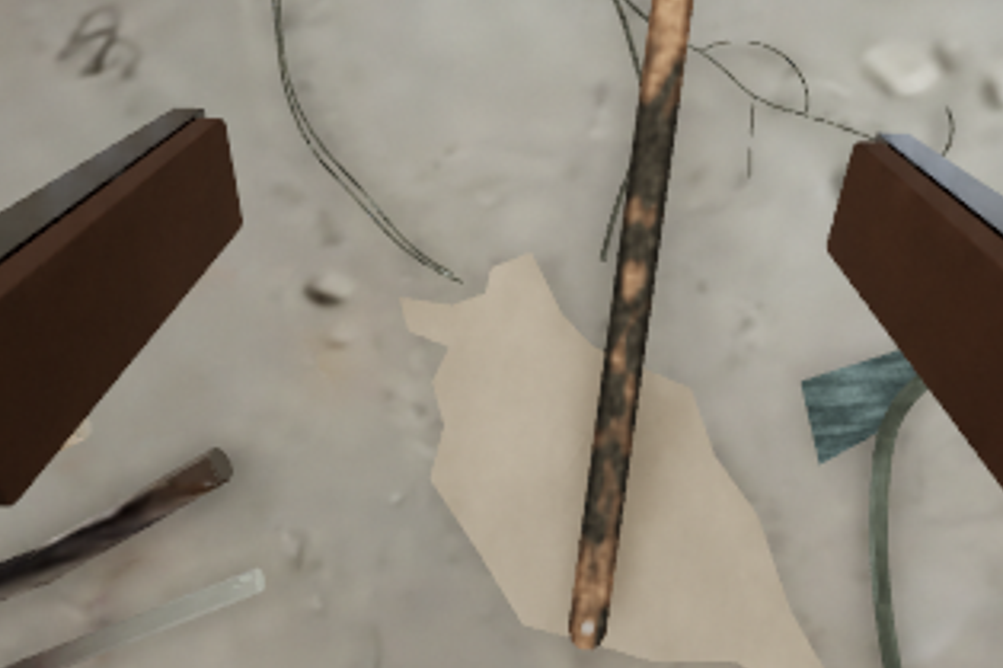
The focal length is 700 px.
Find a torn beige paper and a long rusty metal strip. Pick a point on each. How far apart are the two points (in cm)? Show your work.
Torn beige paper: at (496, 420), depth ≈ 22.6 cm
Long rusty metal strip: at (659, 110), depth ≈ 20.4 cm
Offset in the image plane ≈ 10.8 cm
Depth offset = 22.6 − 20.4 = 2.2 cm
Straight-line distance = √(offset in the image plane² + depth offset²) = √(10.8² + 2.2²) = 11.0 cm
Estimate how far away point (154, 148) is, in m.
0.075
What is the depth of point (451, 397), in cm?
22.6
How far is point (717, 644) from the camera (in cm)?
21.9
